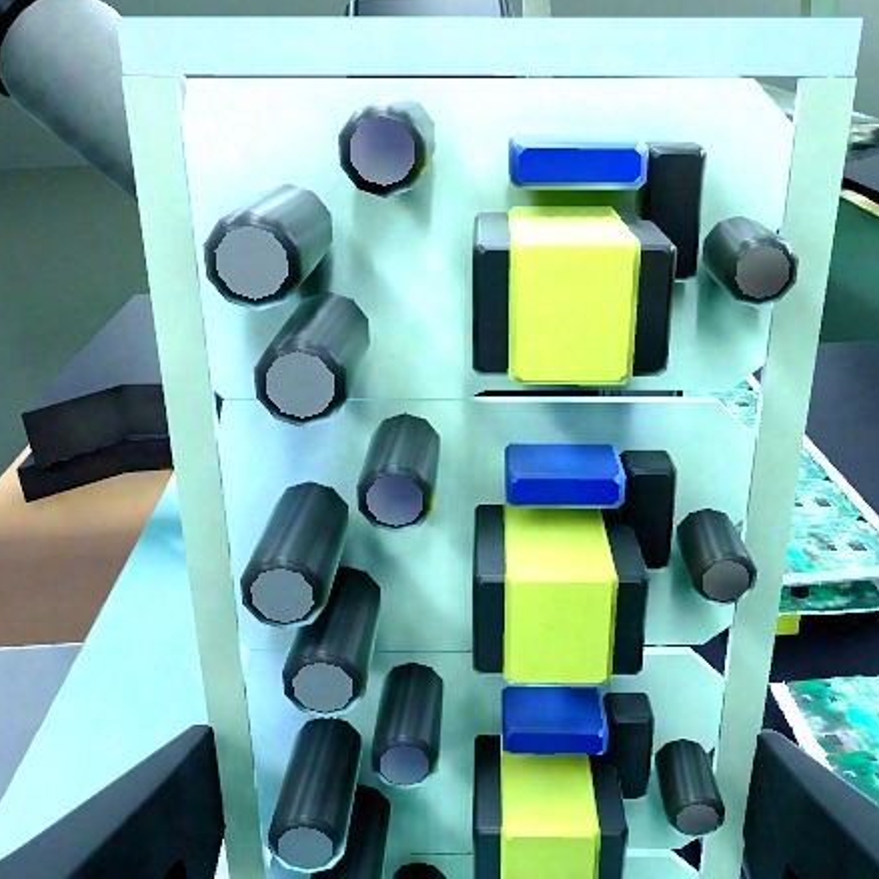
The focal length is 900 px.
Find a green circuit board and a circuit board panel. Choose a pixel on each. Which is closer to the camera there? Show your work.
Green circuit board: pixel (855, 547), depth ≈ 32.6 cm
Circuit board panel: pixel (333, 267), depth ≈ 8.4 cm
Compare the depths: 8.4 < 32.6
Answer: circuit board panel
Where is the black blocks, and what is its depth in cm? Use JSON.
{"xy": [103, 467], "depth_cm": 92.2}
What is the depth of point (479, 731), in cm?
10.3
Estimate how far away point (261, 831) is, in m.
0.11
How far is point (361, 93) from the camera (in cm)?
7.8
